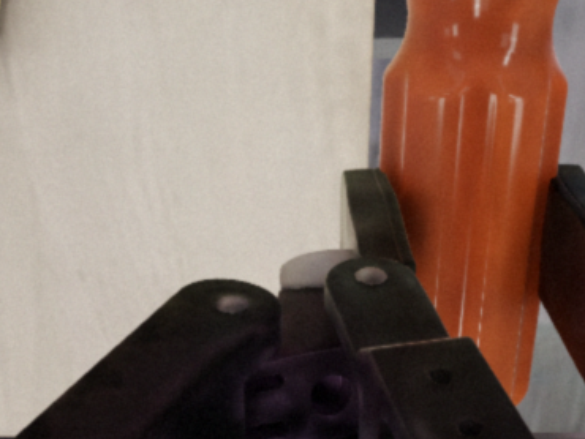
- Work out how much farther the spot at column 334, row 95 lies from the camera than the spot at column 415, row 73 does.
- 14.1 centimeters
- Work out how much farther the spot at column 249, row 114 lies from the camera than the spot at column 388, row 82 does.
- 13.8 centimeters
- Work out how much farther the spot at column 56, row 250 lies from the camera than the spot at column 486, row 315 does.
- 16.9 centimeters
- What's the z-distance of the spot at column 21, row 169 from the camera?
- 31.0 centimeters
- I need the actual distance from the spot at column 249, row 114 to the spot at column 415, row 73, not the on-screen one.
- 14.8 centimeters
